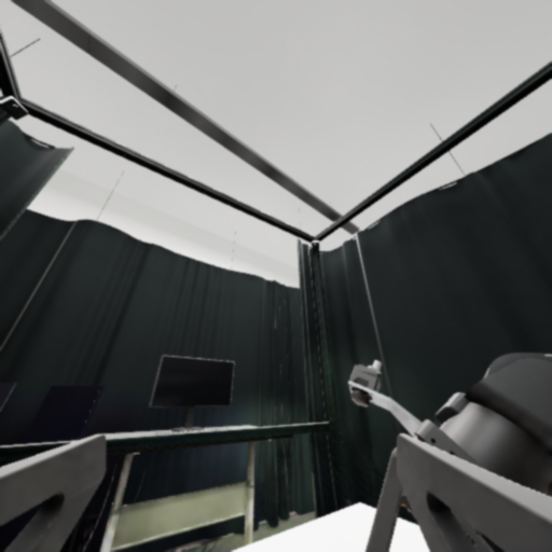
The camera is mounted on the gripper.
(1) How far does the camera sit from the point at 474,387? A rough figure will do. Write numbers in words.
Solution: Seventeen centimetres
(2) i need the depth for the point at 30,169
A rough figure will do. Write numbers in words.
Solution: One hundred twenty-four centimetres
(3) Can you measure the point at 388,536 to the point at 497,328? A rough figure will do. Write numbers in words.
Solution: One hundred forty-six centimetres
